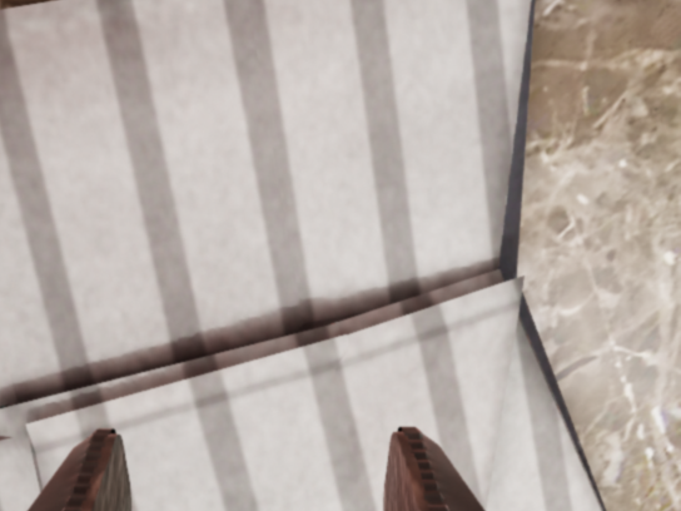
**Question for the scene: gripper goes 0.05 meters ahead in its facing direction — is the surface at column 279, row 347 still beyond it?
A) No
B) Yes**
B

**Is the gripper's aim off the surface at column 279, row 347 by no more than 0.037 meters?
A) No
B) Yes**
A

**how far till the fingertips are even with the surface at column 268, row 193
A) 0.062 meters
B) 0.088 meters**
B

